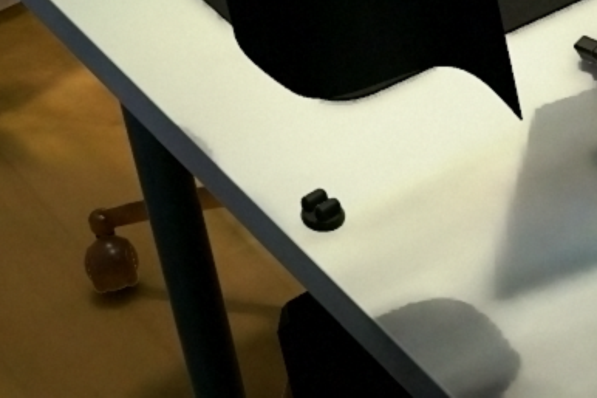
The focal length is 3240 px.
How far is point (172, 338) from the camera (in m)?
3.184
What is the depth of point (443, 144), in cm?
204.5
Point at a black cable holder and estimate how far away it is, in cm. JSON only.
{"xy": [328, 214], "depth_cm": 198.5}
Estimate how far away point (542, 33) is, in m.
2.137
